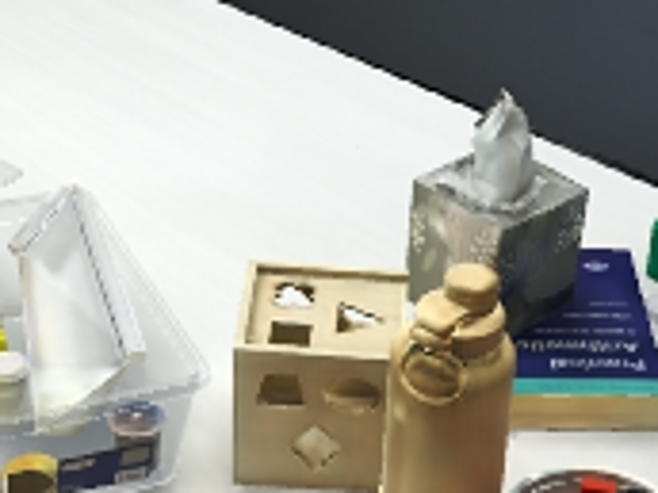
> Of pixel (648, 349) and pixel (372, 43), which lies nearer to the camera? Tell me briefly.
Should be pixel (648, 349).
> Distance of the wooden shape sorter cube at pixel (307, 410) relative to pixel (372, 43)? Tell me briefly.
About 2.26 m apart.
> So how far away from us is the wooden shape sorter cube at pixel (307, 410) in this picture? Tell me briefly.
I'd say 1.69 m.
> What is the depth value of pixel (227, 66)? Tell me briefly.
Roughly 2.39 m.
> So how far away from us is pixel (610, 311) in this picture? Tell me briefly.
Looks like 1.90 m.
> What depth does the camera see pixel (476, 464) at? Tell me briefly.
I'd say 1.58 m.
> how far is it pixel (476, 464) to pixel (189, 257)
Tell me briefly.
About 0.55 m, straight-line.
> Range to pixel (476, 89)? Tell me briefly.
Somewhere near 3.76 m.
